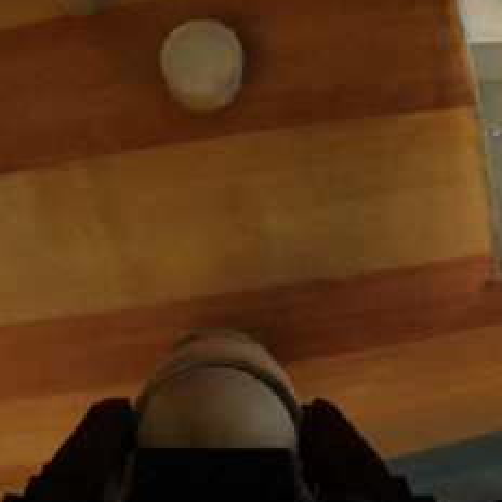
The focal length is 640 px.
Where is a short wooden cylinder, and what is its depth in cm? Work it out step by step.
Pixel: (202, 76)
Edges: (160, 65), (241, 65)
Span in the image = 241 − 160 = 81 px
True span ≈ 2.8 cm
Distance from the camera = focal length × true span / span in the image = 640 × 2.8 / 81 = 22.1 cm
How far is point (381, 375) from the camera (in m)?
0.248
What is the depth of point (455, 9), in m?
0.240
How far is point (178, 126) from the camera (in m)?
0.242
